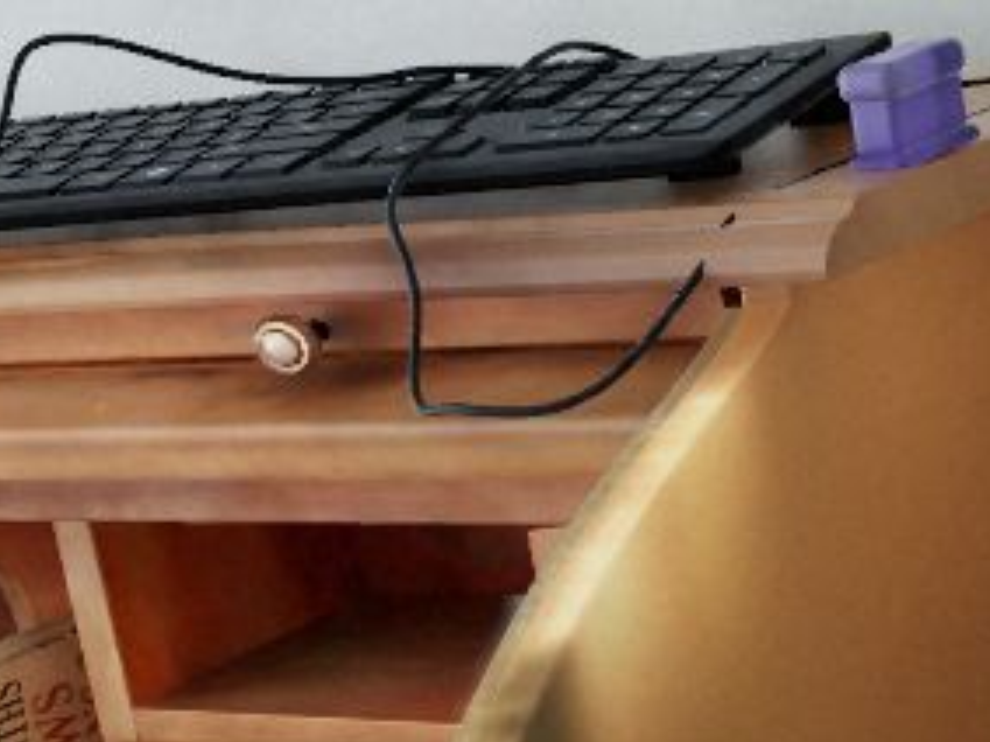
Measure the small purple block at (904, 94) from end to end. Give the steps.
True size ≈ 3.5 cm
Opposite edges: (896, 46), (917, 164)
Size in pixels = √((917 - 896)² + (164 - 46)²) = 120 px
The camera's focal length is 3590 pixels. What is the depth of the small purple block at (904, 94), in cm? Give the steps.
Distance = focal length × true size / size in pixels = 3590 × 3.5 / 120 = 104.7 cm
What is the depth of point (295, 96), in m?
1.233
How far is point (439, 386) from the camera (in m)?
1.085
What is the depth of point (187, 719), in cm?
126.7
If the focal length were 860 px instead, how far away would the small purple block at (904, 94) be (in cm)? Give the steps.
Distance = focal length × true size / size in pixels = 860 × 3.5 / 120 = 25.1 cm
